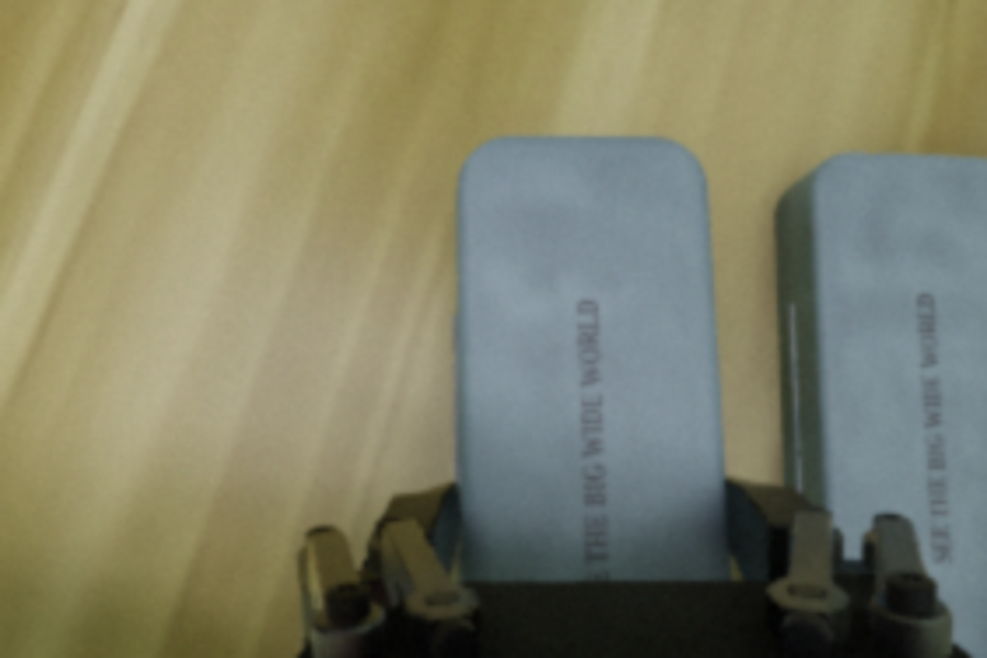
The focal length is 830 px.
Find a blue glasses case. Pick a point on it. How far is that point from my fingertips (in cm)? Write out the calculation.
Where the fingertips would meet: at (585, 486), depth ≈ 22.9 cm
Blue glasses case: at (631, 390), depth ≈ 20.6 cm
Forward = object depth − fingertip depth = 20.6 − 22.9 = -2.3 cm
Right of the fingertips ≈ 1.0 cm
Down from the fingertips ≈ -2.9 cm
Distance = √(forward² + right² + down²) = √((-2.3)² + 1.0² + (-2.9)²) = 3.8 cm
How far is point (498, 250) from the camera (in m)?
0.21
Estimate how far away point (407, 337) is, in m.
0.26
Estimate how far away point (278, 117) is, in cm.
27.3
